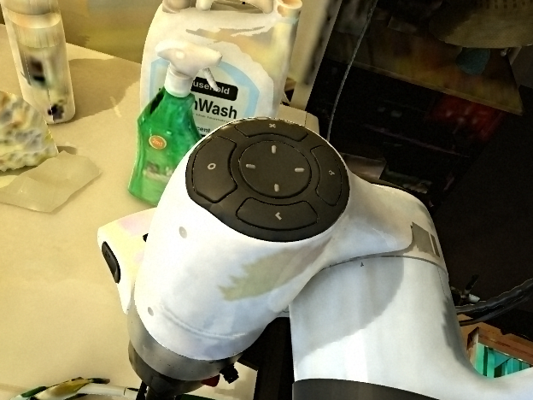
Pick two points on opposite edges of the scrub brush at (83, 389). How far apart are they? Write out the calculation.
Real span ≈ 11.6 cm
Edge pixels: (16, 396), (127, 386)
Span in pixels = √((127 − 16)² + (396 − 386)²) = 111 px
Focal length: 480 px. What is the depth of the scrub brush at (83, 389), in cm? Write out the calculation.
Depth = focal length × real span ÷ span in pixels = 480 × 11.6 ÷ 111 = 50.2 cm
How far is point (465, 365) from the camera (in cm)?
23.2
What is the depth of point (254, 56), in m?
0.683
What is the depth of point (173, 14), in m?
0.670
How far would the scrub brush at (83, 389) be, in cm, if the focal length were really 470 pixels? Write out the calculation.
Depth = focal length × real span ÷ span in pixels = 470 × 11.6 ÷ 111 = 49.1 cm
